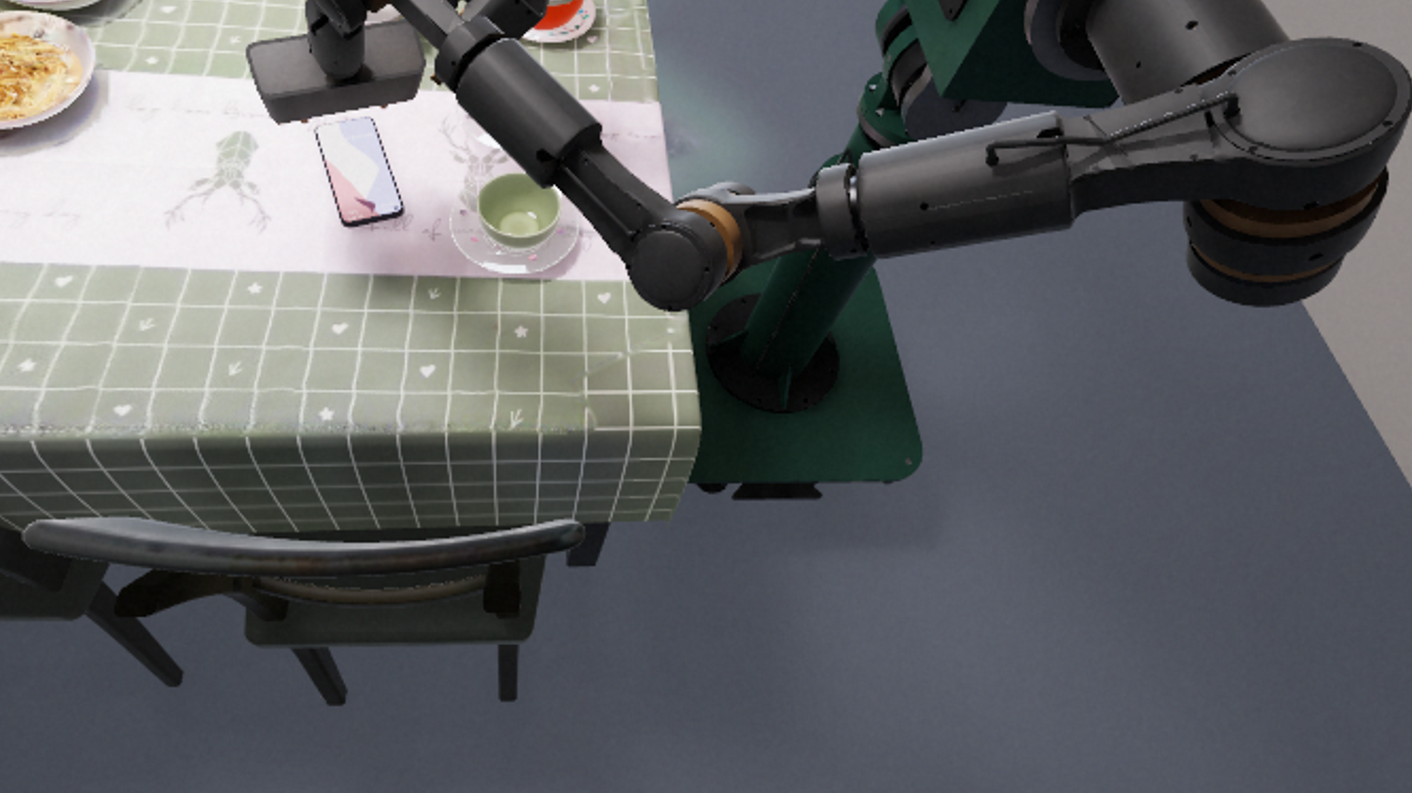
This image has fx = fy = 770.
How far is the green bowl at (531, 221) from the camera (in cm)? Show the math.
Real span: about 9.3 cm
Opposite edges: (477, 210), (561, 210)
Span in pixels = 561 - 477 = 84 px
Distance = focal length * real span / span in pixels = 770 * 9.3 / 84 = 85.3 cm
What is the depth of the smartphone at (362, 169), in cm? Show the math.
Real span: about 6.9 cm
Opposite edges: (328, 180), (387, 162)
Span in pixels = sqrt((387 - 328)^2 + (180 - 162)^2) = 62 px
Distance = focal length * real span / span in pixels = 770 * 6.9 / 62 = 85.7 cm
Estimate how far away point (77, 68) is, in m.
0.90
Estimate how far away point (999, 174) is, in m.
0.46
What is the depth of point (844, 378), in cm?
142.8
